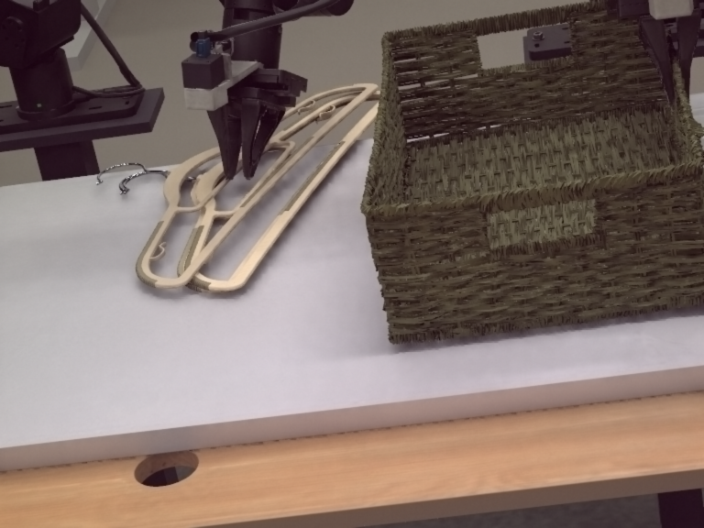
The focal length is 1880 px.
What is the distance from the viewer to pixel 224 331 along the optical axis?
155.4cm

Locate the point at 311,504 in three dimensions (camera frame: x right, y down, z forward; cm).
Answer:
(-2.9, 17.3, 134.8)

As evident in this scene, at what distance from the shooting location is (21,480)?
56.83 inches

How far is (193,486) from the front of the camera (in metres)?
1.40

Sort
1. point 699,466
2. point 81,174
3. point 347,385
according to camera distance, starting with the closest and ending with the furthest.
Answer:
point 699,466, point 347,385, point 81,174

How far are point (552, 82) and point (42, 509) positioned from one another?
660mm

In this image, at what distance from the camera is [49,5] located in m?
1.94

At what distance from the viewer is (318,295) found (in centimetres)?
158.2

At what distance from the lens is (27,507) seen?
1.41 meters

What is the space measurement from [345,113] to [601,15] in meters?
0.29

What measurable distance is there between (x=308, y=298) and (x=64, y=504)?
29.3 cm

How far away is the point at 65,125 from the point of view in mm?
2012

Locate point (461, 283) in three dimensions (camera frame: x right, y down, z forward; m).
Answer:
(0.084, 0.015, 1.442)

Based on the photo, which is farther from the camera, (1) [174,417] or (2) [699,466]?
(1) [174,417]

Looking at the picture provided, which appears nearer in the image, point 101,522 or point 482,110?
point 101,522

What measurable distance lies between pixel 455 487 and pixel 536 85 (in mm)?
552

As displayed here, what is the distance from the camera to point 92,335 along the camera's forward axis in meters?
1.59
